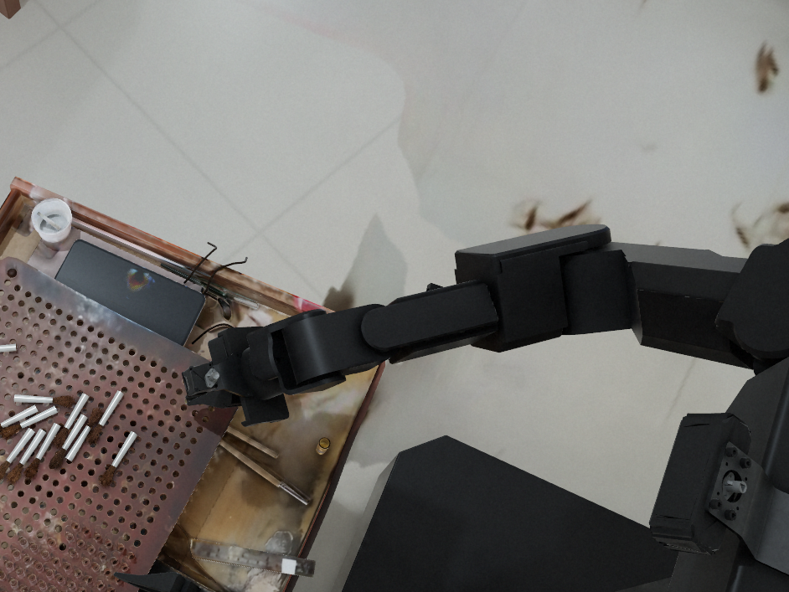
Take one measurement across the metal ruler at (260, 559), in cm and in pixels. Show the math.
Actual span: about 14.2 cm
Endpoints: (190, 547), (314, 568)
Span in the image = sqrt((314 - 190)^2 + (568 - 547)^2) = 126 px
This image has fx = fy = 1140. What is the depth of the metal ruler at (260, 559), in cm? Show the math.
Depth = focal length * actual span / span in the image = 1140 * 14.2 / 126 = 128.5 cm
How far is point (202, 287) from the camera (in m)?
1.37
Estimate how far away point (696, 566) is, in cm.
82.9
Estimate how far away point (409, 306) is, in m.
1.14
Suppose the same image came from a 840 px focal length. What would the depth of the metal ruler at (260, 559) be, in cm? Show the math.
Depth = focal length * actual span / span in the image = 840 * 14.2 / 126 = 94.7 cm
